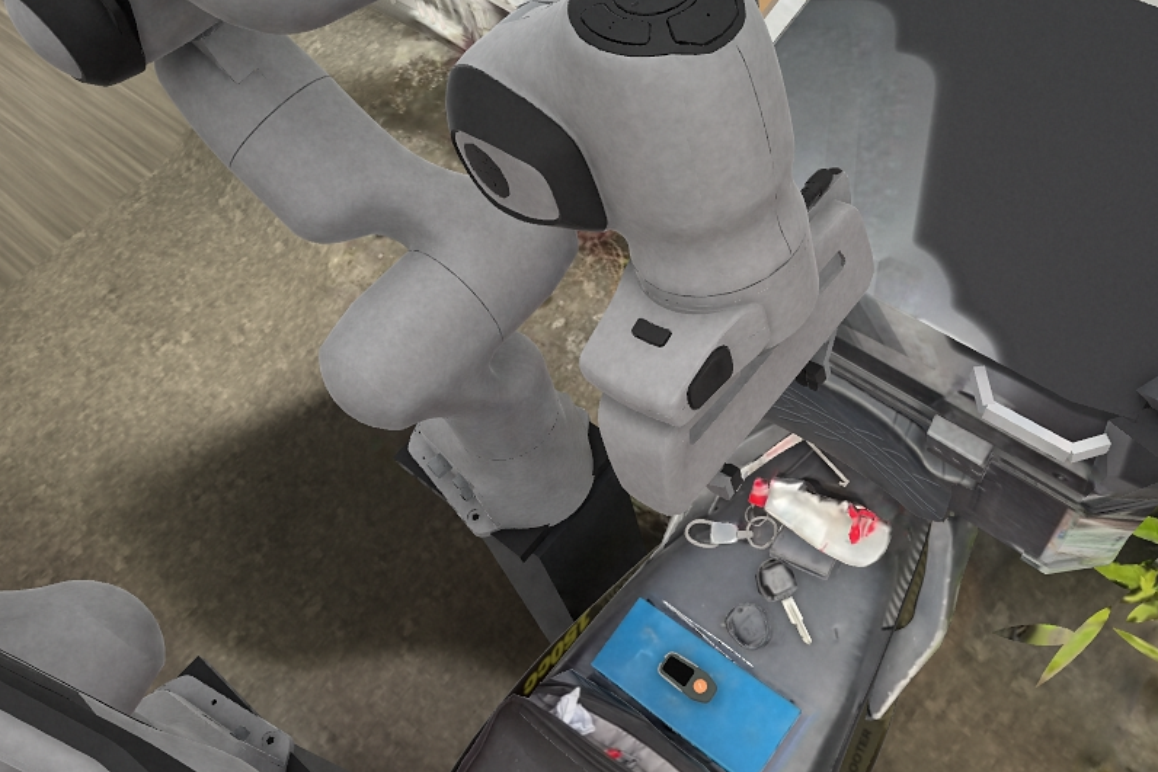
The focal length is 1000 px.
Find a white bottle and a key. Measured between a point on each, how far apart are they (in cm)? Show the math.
White bottle: at (841, 519), depth ≈ 95.0 cm
Key: at (773, 570), depth ≈ 96.8 cm
Gap in the image plane ≈ 8.1 cm
Depth gap = 96.8 - 95.0 = 1.8 cm
Total distance = √(gap in the image plane² + depth gap²) = √(8.1² + 1.8²) = 8.3 cm
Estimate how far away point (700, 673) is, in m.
0.92
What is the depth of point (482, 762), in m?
0.84
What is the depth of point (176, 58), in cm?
74.5
